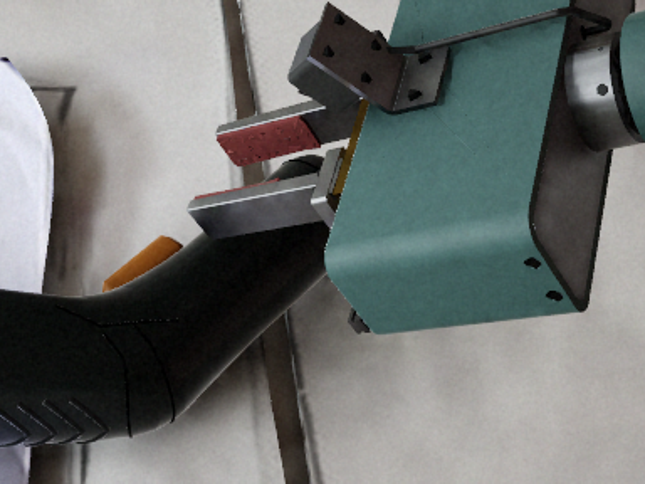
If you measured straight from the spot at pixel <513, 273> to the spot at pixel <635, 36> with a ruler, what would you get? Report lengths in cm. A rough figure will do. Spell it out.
Eight centimetres

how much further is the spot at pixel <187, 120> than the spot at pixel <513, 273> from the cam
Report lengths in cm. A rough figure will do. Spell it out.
Twenty-three centimetres

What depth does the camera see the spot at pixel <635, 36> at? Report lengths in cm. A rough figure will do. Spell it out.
Forty-seven centimetres

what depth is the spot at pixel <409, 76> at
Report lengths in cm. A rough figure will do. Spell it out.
Fifty-one centimetres

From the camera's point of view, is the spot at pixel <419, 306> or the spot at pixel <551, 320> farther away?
The spot at pixel <551, 320>

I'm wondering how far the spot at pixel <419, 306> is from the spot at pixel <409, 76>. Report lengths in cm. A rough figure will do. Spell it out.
Eight centimetres

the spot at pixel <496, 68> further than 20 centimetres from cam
Yes

